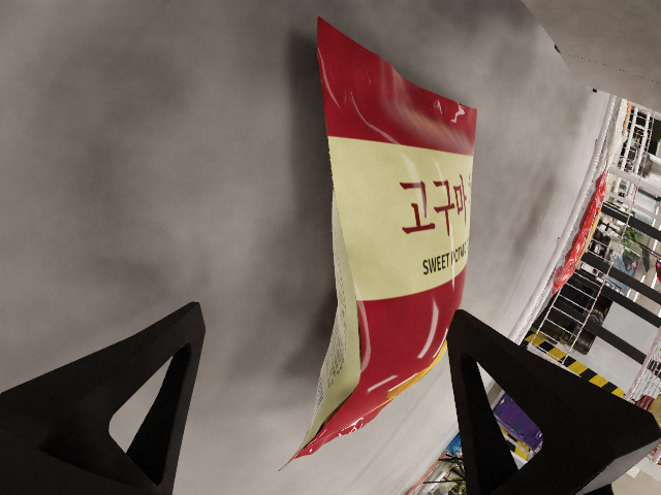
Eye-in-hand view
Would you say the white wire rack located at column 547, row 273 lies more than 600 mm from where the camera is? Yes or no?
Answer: No.
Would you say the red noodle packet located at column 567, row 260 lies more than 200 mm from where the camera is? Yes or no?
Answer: Yes.
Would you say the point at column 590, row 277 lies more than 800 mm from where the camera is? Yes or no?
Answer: Yes.
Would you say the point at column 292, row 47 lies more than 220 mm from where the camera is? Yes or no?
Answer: No.
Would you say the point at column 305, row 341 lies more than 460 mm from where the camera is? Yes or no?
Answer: No.
